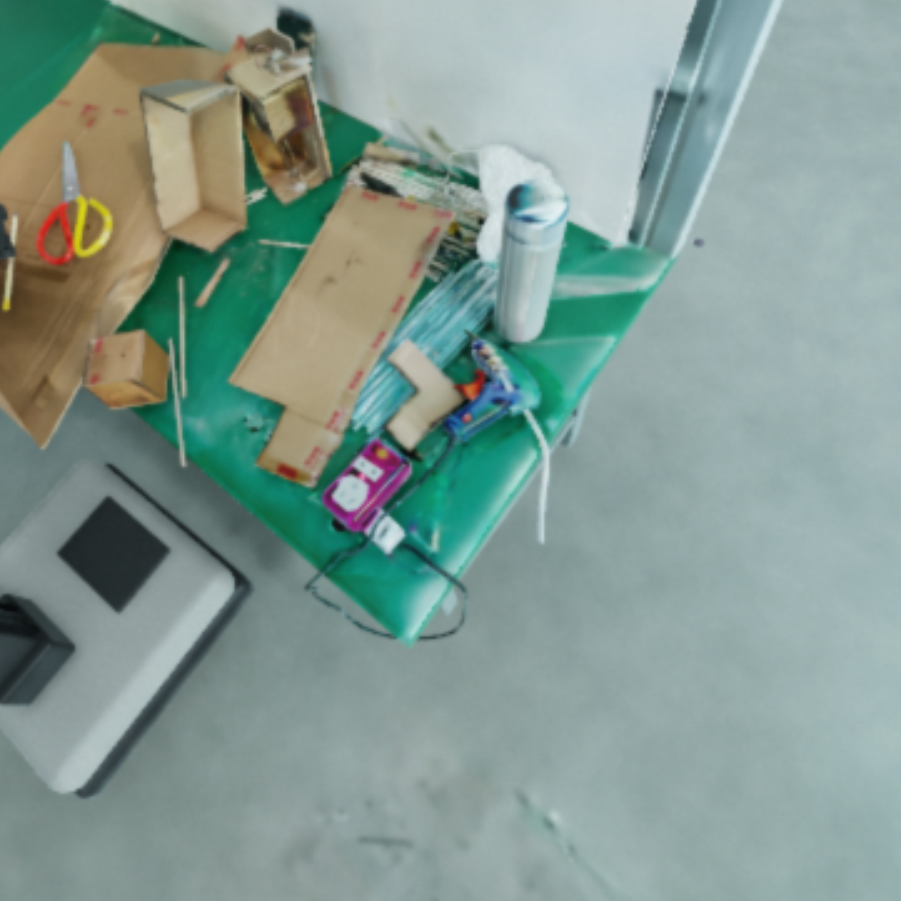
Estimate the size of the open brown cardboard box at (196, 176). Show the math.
True size ≈ 22.7 cm
Edge pixels: (187, 79), (204, 249)
Size in pixels = √((204 − 187)² + (249 − 79)²) = 171 px
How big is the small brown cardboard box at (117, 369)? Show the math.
True size ≈ 11.0 cm
Edge pixels: (82, 374), (169, 364)
Size in pixels = √((169 − 82)² + (374 − 364)²) = 88 px
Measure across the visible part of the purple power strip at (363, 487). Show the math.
True size ≈ 11.0 cm
Edge pixels: (332, 519), (400, 452)
Size in pixels = √((400 − 332)² + (519 − 452)²) = 95 px
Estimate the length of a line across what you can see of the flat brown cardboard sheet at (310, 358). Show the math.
True size ≈ 42.3 cm
Edge pixels: (256, 466), (392, 197)
Size in pixels = √((392 − 256)² + (466 − 197)²) = 301 px
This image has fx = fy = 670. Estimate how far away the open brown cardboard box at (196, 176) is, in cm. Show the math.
Distance from the camera = focal length × true size / size in pixels = 670 × 22.7 / 171 = 88.9 cm
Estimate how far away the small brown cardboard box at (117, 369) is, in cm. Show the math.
Distance from the camera = focal length × true size / size in pixels = 670 × 11.0 / 88 = 83.8 cm
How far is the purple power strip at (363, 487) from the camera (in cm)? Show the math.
Distance from the camera = focal length × true size / size in pixels = 670 × 11.0 / 95 = 77.6 cm
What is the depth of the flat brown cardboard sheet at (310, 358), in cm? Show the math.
Distance from the camera = focal length × true size / size in pixels = 670 × 42.3 / 301 = 94.2 cm
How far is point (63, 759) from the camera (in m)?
1.201
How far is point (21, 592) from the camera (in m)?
1.358
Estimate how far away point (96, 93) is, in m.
1.159
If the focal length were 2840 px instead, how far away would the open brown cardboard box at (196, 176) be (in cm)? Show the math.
Distance from the camera = focal length × true size / size in pixels = 2840 × 22.7 / 171 = 377.0 cm
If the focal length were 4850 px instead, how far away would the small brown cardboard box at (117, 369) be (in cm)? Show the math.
Distance from the camera = focal length × true size / size in pixels = 4850 × 11.0 / 88 = 606.2 cm
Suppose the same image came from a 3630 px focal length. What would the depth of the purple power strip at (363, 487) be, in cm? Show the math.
Distance from the camera = focal length × true size / size in pixels = 3630 × 11.0 / 95 = 420.3 cm
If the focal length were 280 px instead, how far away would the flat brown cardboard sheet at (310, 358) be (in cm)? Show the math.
Distance from the camera = focal length × true size / size in pixels = 280 × 42.3 / 301 = 39.3 cm
